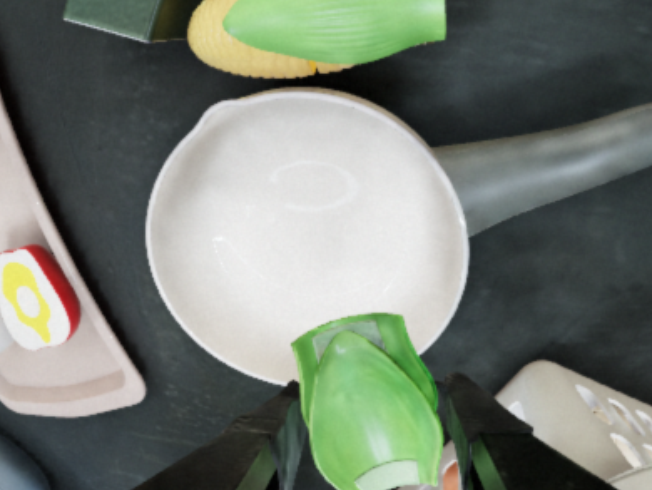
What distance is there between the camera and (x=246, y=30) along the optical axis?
0.109 m

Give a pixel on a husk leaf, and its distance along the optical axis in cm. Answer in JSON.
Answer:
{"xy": [303, 347], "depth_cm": 10.2}

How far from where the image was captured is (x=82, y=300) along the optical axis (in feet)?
0.644

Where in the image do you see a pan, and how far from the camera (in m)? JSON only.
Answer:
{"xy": [320, 194], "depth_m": 0.172}

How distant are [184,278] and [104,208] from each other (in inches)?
2.10

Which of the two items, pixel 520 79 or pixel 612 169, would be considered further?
pixel 520 79

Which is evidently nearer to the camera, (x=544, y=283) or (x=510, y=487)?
(x=510, y=487)

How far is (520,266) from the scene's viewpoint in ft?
0.590

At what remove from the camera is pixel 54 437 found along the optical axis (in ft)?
0.923

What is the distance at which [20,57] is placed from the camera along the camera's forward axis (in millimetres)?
159

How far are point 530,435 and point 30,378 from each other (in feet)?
0.978

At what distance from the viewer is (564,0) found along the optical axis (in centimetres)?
13.0

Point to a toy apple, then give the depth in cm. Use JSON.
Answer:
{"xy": [52, 308], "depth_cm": 18.4}

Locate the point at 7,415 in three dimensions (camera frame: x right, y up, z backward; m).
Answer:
(-0.260, -0.131, -0.281)

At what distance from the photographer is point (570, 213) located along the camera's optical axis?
0.166 meters

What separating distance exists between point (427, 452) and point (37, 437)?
1.069 ft

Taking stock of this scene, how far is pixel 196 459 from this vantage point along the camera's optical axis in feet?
0.256

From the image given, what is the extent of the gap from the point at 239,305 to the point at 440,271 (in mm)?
86

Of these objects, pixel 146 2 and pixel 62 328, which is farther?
pixel 62 328

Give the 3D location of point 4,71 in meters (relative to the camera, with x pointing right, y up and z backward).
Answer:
(-0.153, 0.078, -0.162)
